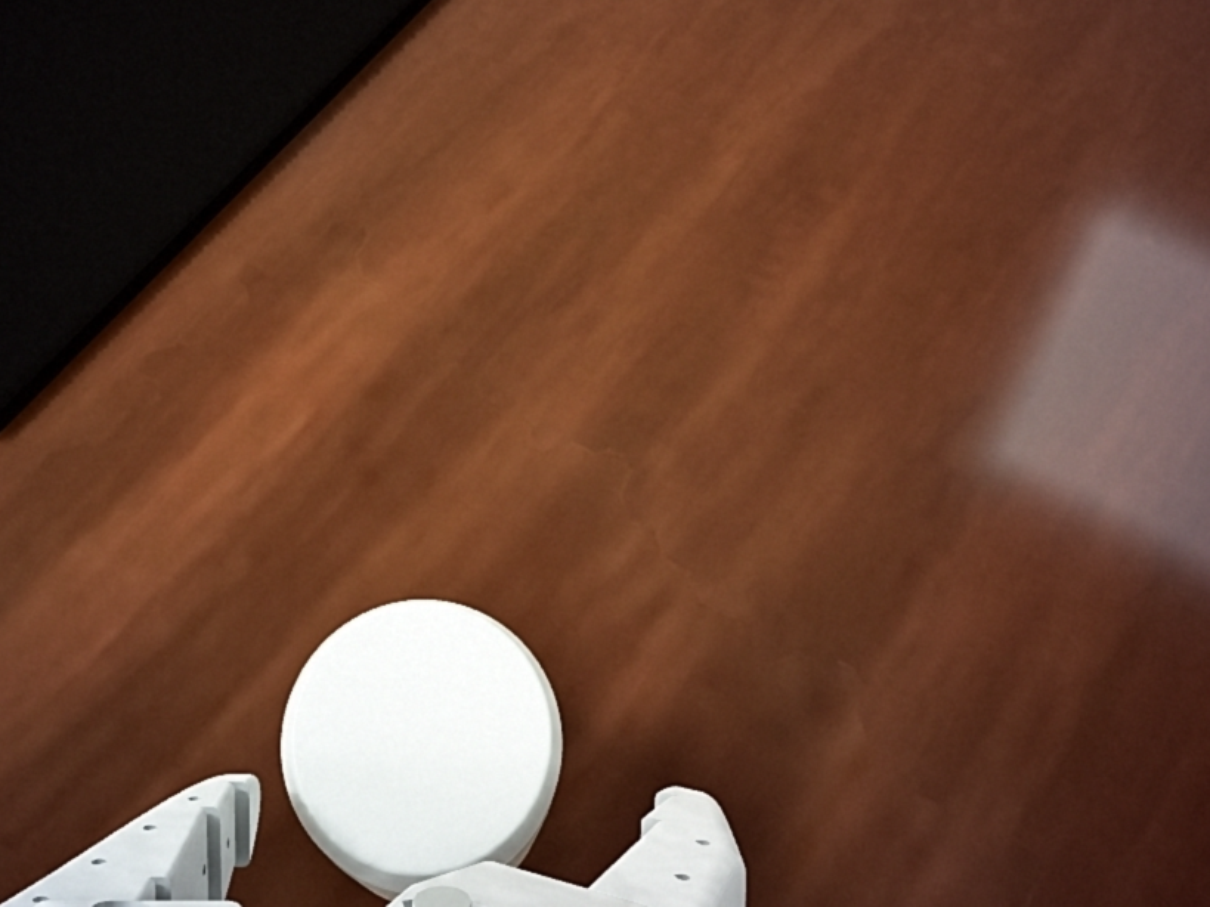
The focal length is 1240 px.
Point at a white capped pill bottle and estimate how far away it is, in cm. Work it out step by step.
Location: (454, 700)
Opposite edges: (285, 780), (558, 708)
Span in pixels = √((558 − 285)² + (780 − 708)²) = 282 px
Actual span ≈ 4.0 cm
Depth = focal length × actual span / span in pixels = 1240 × 4.0 / 282 = 17.6 cm
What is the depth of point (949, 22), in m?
0.31
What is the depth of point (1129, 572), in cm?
24.7
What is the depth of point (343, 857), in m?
0.17
